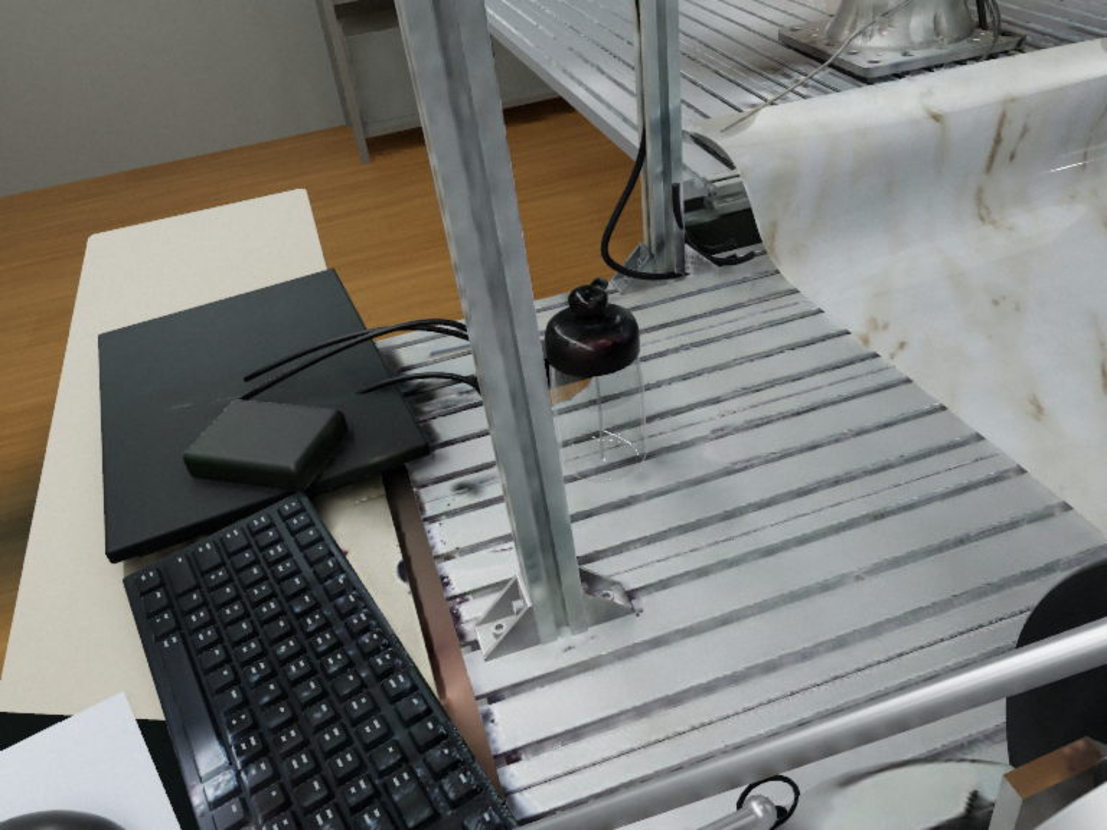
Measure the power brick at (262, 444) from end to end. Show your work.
Real size: about 10.3 cm
Endpoints: (197, 438), (334, 451)
Size in pixels = sqrt((334 - 197)^2 + (451 - 438)^2) = 138 px
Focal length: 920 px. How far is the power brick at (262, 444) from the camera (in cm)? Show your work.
Depth = focal length * real size / size in pixels = 920 * 10.3 / 138 = 68.7 cm
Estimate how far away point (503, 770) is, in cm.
48.1
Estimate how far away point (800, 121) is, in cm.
93.9
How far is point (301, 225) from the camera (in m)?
1.113
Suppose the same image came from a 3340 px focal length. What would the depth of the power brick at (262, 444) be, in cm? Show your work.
Depth = focal length * real size / size in pixels = 3340 * 10.3 / 138 = 249.3 cm
